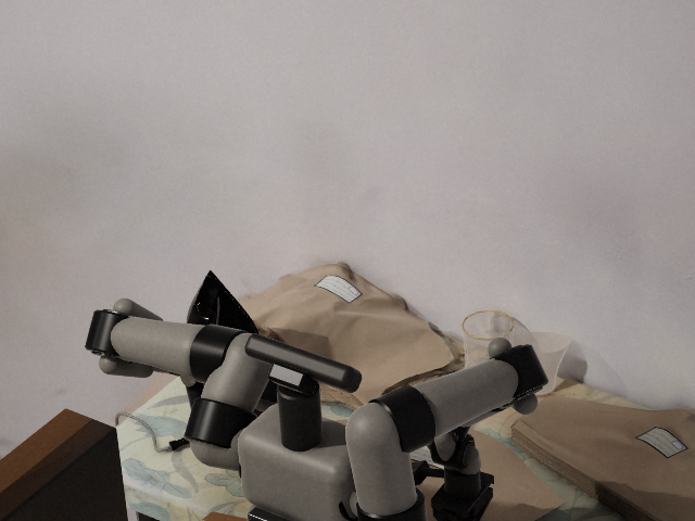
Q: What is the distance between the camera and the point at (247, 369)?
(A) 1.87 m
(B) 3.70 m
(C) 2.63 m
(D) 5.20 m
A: (B) 3.70 m
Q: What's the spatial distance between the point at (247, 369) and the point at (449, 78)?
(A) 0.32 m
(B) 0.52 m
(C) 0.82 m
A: (C) 0.82 m
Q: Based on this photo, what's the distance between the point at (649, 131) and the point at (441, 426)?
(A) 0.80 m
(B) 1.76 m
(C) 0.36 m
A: (A) 0.80 m
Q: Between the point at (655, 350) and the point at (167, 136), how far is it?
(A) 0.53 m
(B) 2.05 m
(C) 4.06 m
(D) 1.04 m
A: (D) 1.04 m
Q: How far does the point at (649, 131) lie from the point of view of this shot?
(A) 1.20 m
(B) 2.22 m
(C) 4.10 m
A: (C) 4.10 m
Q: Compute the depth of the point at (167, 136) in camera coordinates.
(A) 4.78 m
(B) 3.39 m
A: (A) 4.78 m
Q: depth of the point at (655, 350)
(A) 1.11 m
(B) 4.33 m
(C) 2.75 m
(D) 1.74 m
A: (B) 4.33 m
